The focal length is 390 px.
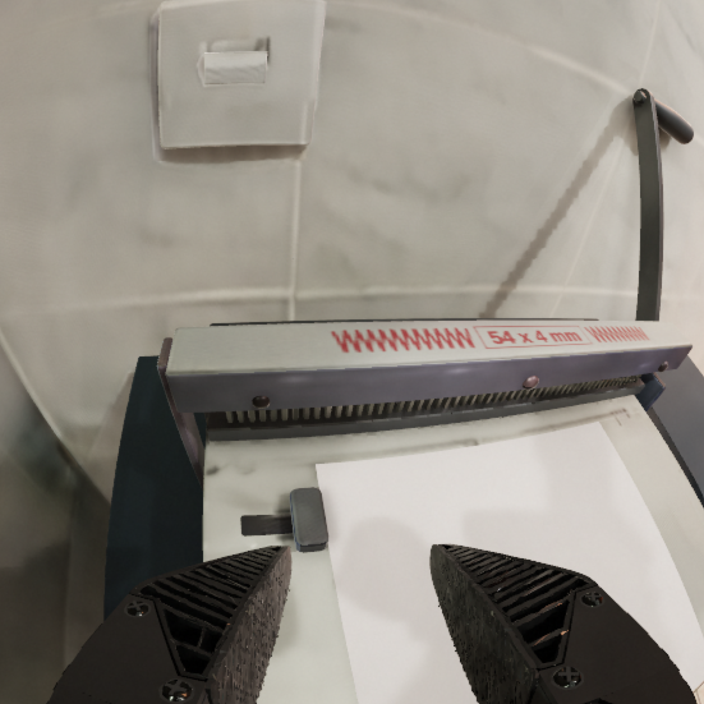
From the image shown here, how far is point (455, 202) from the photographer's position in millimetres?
332

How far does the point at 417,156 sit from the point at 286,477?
10.50 inches

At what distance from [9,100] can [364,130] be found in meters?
0.297

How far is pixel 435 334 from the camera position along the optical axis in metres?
0.188

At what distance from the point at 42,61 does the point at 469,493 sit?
42.1 cm

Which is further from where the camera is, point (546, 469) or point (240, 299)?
point (240, 299)

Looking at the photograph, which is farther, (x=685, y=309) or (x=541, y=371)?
(x=685, y=309)

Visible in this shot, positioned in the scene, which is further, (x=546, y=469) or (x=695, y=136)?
(x=695, y=136)

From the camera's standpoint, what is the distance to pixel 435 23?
0.214 meters

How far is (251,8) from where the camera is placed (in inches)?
7.12

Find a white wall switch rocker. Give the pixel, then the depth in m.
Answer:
[217, 63], 0.202 m

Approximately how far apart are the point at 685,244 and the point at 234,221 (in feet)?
2.086

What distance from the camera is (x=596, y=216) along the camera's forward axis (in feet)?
1.211

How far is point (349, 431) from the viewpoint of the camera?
218 millimetres

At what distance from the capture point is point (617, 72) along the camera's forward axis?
247 millimetres

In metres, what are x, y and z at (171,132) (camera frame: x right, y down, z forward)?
(-0.133, -0.162, 0.232)

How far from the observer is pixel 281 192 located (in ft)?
0.967

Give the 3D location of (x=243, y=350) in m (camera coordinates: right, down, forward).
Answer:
(-0.047, -0.001, 0.163)
